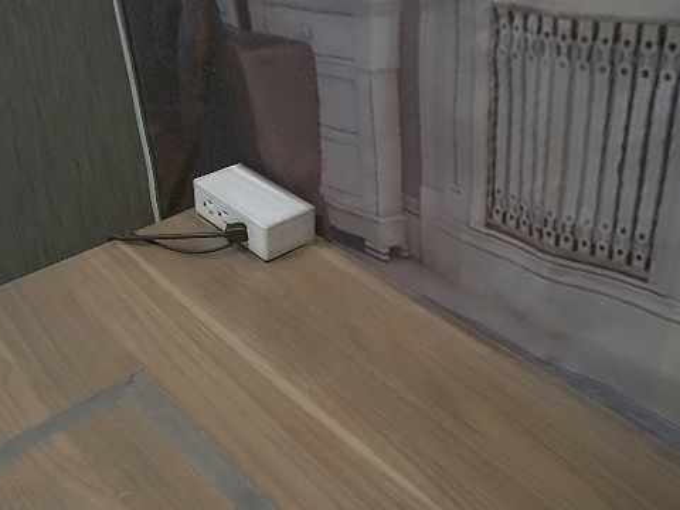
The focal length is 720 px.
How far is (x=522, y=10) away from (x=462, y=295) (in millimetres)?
275

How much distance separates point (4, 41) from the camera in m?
1.719

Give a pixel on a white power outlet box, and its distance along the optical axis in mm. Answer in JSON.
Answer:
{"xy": [228, 206], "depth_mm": 787}

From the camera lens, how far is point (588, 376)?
61.5 cm

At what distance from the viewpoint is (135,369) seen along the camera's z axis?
0.638 m

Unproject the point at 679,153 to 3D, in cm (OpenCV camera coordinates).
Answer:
(21.9, -6.6, 47.9)

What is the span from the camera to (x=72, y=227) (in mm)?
2076

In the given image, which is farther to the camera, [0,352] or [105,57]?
[105,57]

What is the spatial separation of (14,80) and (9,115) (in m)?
0.093

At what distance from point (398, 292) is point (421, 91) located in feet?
0.712

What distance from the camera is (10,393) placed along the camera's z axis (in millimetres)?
609

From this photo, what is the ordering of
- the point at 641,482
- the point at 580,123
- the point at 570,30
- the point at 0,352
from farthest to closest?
the point at 0,352
the point at 641,482
the point at 580,123
the point at 570,30

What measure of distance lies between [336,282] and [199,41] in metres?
0.341

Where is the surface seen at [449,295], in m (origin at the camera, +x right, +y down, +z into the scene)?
(0.105, 0.039, 0.699)

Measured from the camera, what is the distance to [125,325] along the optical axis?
2.254 ft

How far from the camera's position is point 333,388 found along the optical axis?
624 mm

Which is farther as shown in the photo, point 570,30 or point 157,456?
point 157,456

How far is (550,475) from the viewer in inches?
21.88
